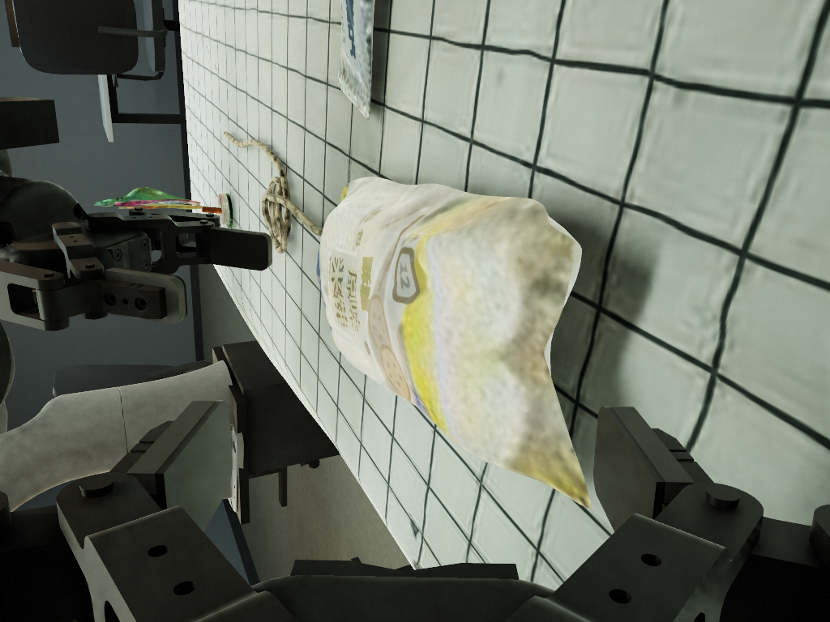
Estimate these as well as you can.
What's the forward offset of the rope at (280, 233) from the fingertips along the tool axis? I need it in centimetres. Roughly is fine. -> The rope at (280, 233): 39 cm.
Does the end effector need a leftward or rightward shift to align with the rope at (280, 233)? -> I'd say left.
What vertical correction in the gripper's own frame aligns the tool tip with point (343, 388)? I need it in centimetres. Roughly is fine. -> It's 11 cm down in the gripper's frame.
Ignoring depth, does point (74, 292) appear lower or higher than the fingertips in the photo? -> In the photo, point (74, 292) appears higher than the fingertips.
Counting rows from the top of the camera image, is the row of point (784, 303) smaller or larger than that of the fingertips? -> The row number is smaller for point (784, 303).
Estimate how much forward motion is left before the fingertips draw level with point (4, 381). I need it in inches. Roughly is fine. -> Around 11 in forward.
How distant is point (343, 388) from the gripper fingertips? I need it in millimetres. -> Roughly 328 mm.
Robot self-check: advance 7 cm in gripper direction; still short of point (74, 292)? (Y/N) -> Y
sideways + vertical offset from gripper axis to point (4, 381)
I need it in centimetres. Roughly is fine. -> Shift 30 cm to the left and 10 cm down.
